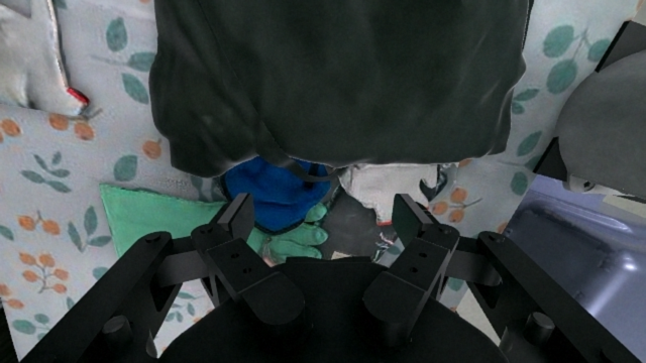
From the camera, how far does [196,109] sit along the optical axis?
0.709 feet

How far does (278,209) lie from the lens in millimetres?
304

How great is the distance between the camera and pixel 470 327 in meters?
0.063

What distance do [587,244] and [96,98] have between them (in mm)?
698

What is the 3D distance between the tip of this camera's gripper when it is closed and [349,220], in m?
0.168

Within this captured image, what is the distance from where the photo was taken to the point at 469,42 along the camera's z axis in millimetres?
182

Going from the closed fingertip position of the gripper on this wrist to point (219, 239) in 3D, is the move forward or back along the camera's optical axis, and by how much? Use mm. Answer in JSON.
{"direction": "back", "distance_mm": 59}

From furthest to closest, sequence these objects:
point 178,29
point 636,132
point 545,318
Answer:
point 636,132
point 178,29
point 545,318

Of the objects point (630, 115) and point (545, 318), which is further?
point (630, 115)

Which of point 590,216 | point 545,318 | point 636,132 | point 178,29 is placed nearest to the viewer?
point 545,318

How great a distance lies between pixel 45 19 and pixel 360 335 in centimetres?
37.8

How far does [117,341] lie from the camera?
60 mm

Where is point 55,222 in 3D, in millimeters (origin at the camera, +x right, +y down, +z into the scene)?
(-356, 54, 320)

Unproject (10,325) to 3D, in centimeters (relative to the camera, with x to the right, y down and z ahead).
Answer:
(-49.8, 22.9, 38.5)

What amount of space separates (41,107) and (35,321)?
1.186 feet

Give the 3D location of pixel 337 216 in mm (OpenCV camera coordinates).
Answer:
(19, 45, 311)

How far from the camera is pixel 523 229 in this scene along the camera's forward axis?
1.579ft

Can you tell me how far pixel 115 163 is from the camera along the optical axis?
0.962ft

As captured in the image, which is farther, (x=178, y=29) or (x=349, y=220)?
(x=349, y=220)

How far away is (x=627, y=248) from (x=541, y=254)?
4.15 inches

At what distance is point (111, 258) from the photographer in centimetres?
34.3

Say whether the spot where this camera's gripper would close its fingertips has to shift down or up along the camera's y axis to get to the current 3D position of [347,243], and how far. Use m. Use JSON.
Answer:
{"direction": "down", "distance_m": 0.070}

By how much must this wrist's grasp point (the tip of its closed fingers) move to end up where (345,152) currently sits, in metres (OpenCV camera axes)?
(0.020, -0.040, 0.063)

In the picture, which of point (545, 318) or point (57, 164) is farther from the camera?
point (57, 164)

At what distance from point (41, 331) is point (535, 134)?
2.553 feet

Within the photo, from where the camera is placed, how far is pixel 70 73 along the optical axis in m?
0.257

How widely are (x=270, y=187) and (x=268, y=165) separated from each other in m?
0.027
